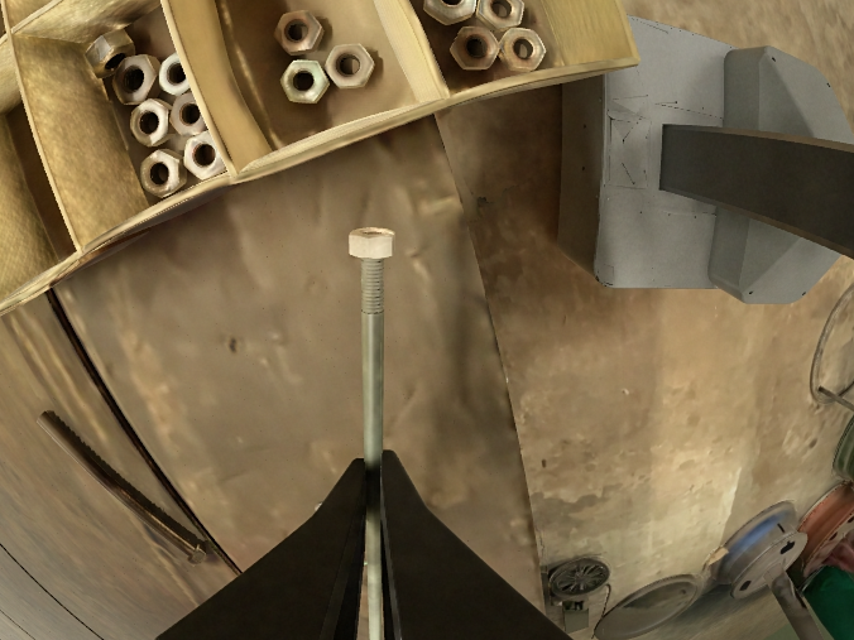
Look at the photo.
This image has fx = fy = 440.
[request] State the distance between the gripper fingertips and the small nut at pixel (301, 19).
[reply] about 119mm
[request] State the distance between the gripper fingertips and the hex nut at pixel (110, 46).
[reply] about 136mm
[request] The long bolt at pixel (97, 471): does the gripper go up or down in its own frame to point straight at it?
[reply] down
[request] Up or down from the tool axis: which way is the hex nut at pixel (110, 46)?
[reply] up
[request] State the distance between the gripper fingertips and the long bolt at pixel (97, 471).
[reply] about 137mm
